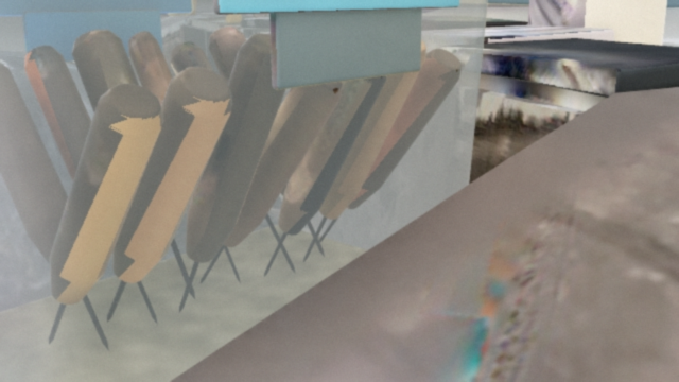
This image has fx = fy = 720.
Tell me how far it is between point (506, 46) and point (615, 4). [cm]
15.6
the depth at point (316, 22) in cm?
25.1
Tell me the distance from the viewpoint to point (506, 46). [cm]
41.5
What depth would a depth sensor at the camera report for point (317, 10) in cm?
24.8
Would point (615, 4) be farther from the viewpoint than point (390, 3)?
yes
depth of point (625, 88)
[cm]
30.4
